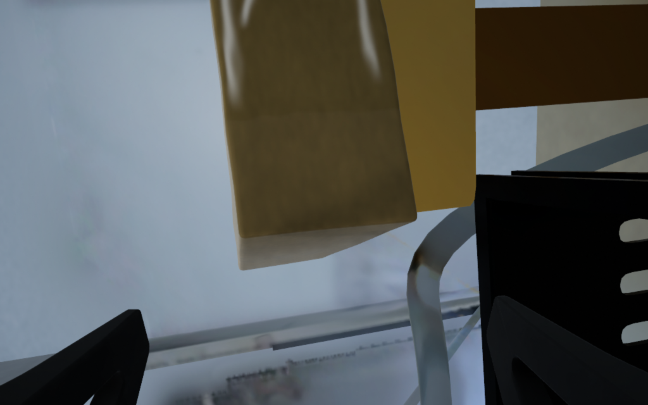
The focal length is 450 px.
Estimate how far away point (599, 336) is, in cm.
25.9
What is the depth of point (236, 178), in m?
0.145
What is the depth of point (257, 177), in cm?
14.7
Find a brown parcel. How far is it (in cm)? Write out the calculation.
Location: (311, 199)
Edge pixels: (224, 135), (400, 114)
Apparent size = sqrt((400 - 224)^2 + (135 - 114)^2) = 177 px
Real size ≈ 6.2 cm
Depth = focal length * real size / apparent size = 450 * 6.2 / 177 = 15.8 cm
